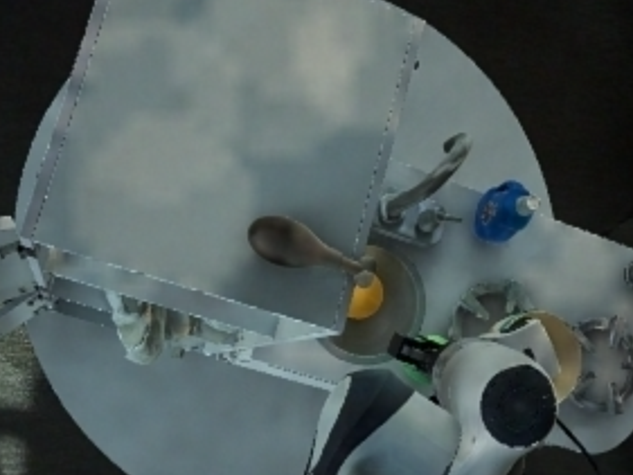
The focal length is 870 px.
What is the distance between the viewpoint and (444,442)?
74.4 centimetres

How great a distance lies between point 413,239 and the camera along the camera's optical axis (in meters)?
1.123

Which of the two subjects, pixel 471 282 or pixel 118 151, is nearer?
pixel 118 151

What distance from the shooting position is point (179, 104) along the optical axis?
0.697 m

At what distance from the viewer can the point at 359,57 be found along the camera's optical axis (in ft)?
2.440

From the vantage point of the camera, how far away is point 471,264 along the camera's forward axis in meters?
1.158

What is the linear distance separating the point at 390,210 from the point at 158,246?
47.7 centimetres

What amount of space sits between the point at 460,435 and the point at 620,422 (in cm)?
53.0

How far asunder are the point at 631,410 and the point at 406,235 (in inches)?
16.52

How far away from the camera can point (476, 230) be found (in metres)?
1.151

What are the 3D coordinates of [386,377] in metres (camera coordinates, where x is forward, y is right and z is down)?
(0.759, 0.062, 0.124)

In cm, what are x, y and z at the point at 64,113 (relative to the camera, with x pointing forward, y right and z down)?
(67.2, -18.7, -9.1)

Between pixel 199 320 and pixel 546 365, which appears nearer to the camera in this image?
pixel 546 365

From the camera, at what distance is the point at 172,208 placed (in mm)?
683

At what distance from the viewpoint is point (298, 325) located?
0.824 meters

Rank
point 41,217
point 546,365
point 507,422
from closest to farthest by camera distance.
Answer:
point 41,217 < point 507,422 < point 546,365

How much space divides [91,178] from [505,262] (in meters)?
0.663
